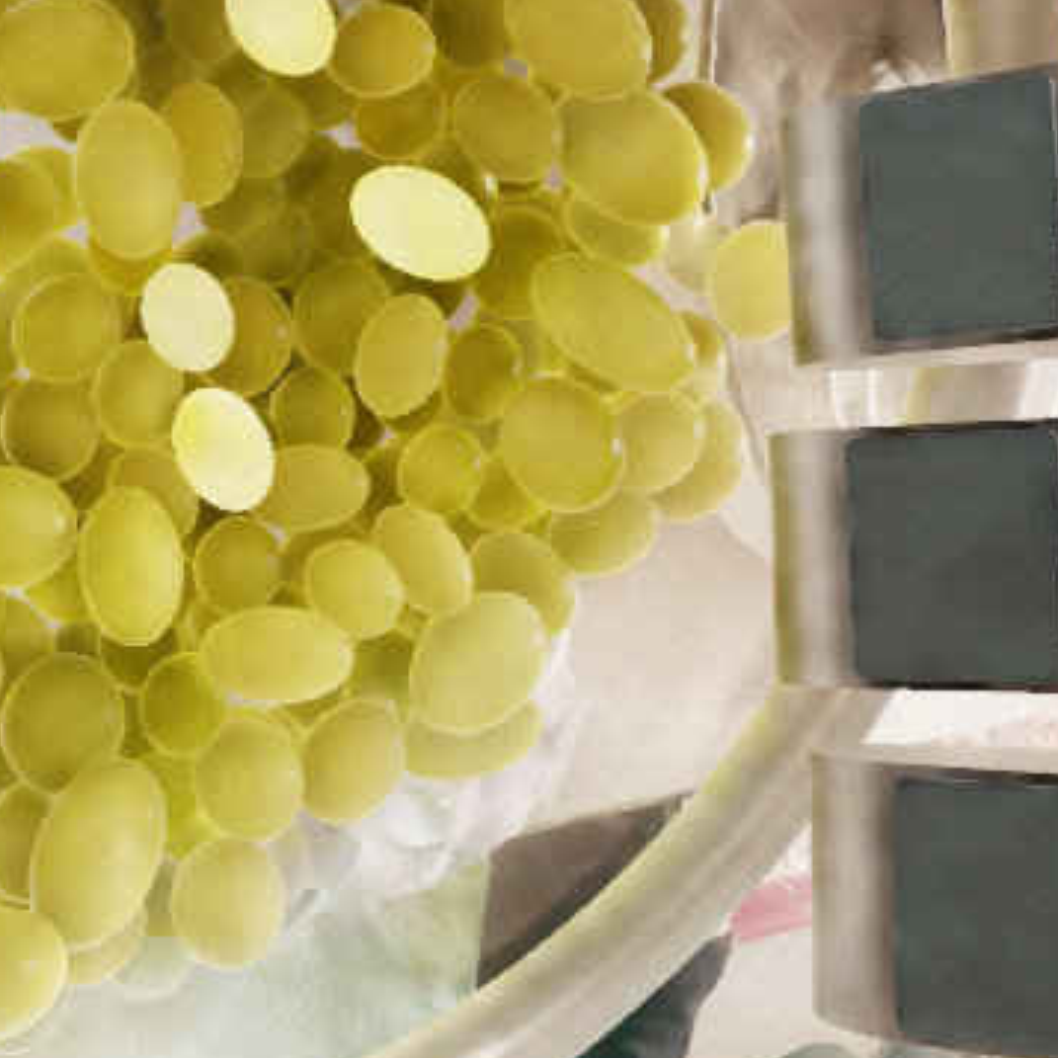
In reality, the loose grape at (481, 650) is 2.6 cm wide.
The true width of the green grape at (114, 194) is 1.6 cm.
